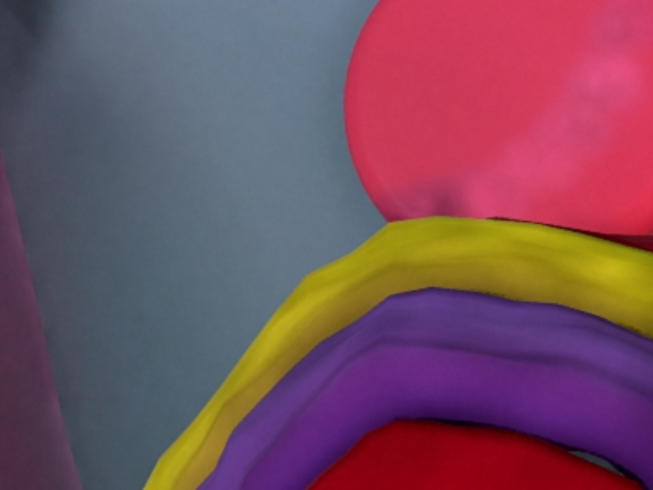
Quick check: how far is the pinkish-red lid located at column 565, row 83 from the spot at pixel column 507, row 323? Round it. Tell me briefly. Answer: It's about 11 centimetres.
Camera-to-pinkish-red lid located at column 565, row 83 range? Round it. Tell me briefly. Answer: Depth: 17 centimetres.
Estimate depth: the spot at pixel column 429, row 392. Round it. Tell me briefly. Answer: Approximately 7 centimetres.
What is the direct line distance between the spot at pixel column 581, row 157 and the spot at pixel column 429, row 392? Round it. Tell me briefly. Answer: It's about 11 centimetres.
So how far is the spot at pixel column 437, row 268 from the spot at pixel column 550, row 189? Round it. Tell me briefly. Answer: Best guess: 10 centimetres.
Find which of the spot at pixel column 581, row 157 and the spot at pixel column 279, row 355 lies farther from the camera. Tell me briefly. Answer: The spot at pixel column 581, row 157 lies farther out.
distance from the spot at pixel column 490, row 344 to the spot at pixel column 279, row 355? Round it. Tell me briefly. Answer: I'd say 2 centimetres.
